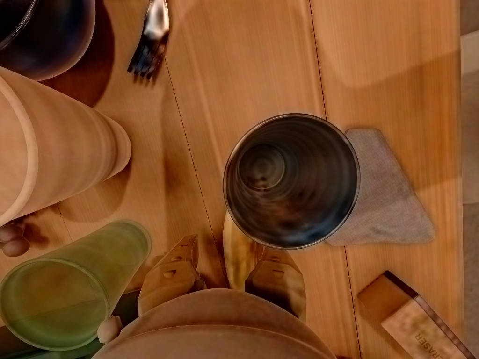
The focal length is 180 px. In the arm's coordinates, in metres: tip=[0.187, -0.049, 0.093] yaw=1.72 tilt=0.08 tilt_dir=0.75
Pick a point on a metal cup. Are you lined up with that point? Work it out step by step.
Metal cup: at (274, 165)
Where the gripper would land: (230, 236)
Offset right in the image ~ 0.047 m
Offset up in the image ~ 0.081 m
Image right, in the arm's axes = (cos(yaw), sin(yaw)) = (cos(1.72), sin(1.72)) = (-0.149, 0.989)
Image up, in the arm's axes = (-sin(yaw), cos(yaw)) = (-0.989, -0.149)
Move = offset right * image right + offset up * image up = 0.047 * (-0.149, 0.989) + 0.081 * (-0.989, -0.149) = (-0.087, 0.034) m
Target = tip + move = (0.187, -0.049) + (-0.087, 0.034) = (0.100, -0.015) m
Length of the move = sqrt((-0.087)**2 + 0.034**2) = 0.093 m
Lined up (within 0.02 m)? 0.093 >= 0.02, so no
